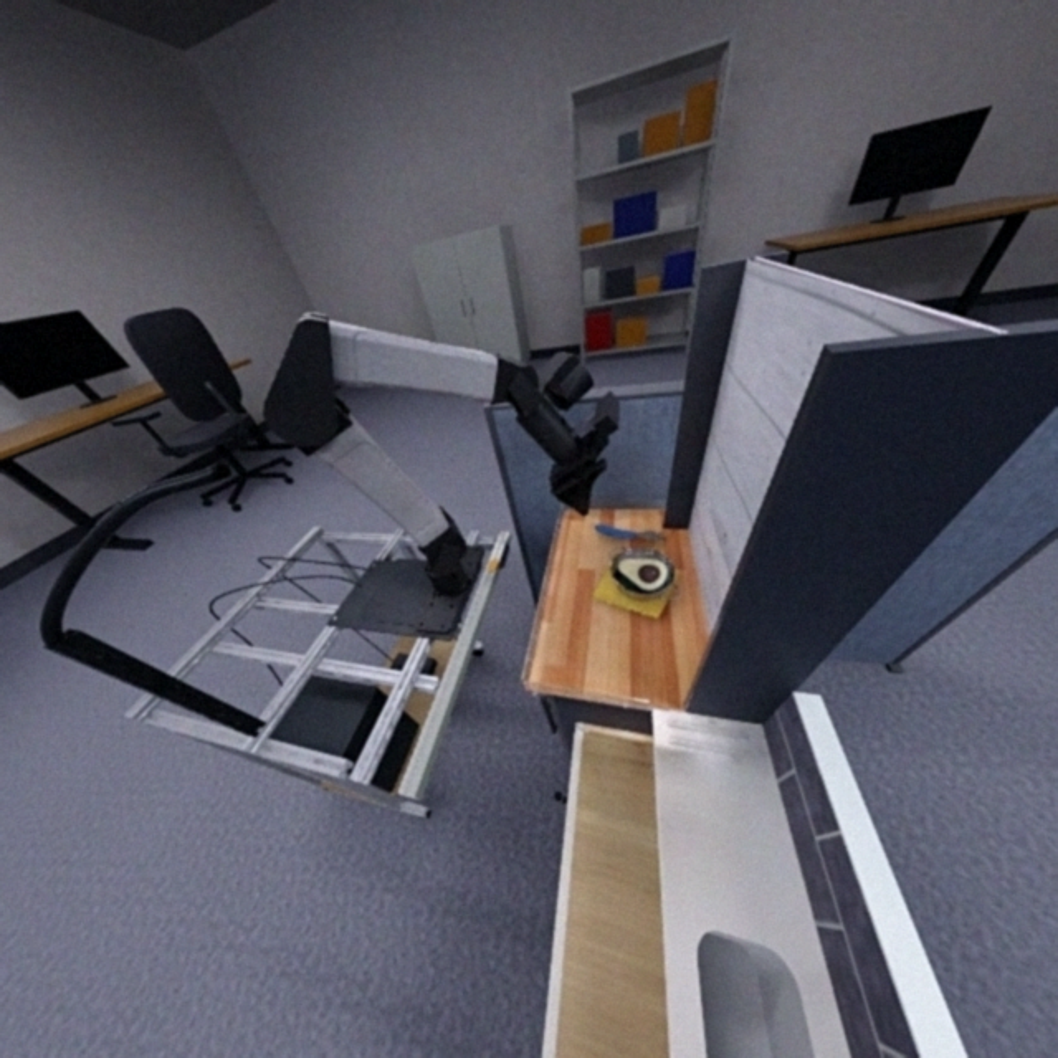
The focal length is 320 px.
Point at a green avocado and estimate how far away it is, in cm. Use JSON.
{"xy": [652, 581], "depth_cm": 50.9}
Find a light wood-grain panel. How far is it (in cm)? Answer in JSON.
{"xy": [559, 931], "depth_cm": 36.8}
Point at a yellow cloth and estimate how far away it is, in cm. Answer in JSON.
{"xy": [607, 582], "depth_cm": 56.2}
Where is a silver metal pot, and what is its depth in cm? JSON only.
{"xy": [633, 595], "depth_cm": 51.3}
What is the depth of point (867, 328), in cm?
18.6
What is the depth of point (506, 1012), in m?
0.611
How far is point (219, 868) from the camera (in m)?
0.838
